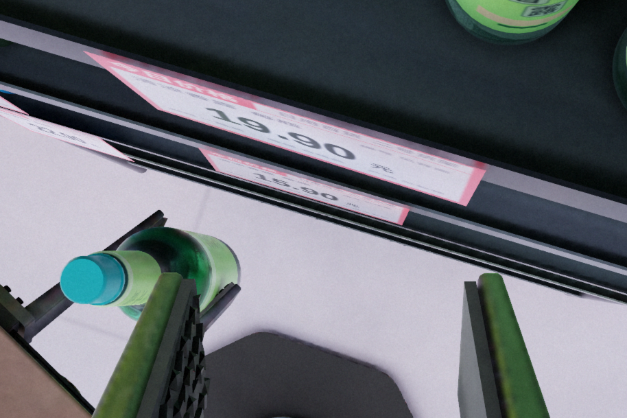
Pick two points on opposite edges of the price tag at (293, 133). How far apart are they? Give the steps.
True span ~ 14.1 cm
Endpoints: (123, 82), (476, 188)
Span in pixels = sqrt((476 - 123)**2 + (188 - 82)**2) = 369 px
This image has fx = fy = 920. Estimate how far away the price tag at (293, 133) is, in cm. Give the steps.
Distance from the camera = focal length * true span / span in pixels = 920 * 14.1 / 369 = 35.2 cm
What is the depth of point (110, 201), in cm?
159.8
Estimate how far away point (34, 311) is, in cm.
43.1
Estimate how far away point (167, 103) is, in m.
0.376
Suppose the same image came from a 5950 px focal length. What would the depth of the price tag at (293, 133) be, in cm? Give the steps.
Distance from the camera = focal length * true span / span in pixels = 5950 * 14.1 / 369 = 227.4 cm
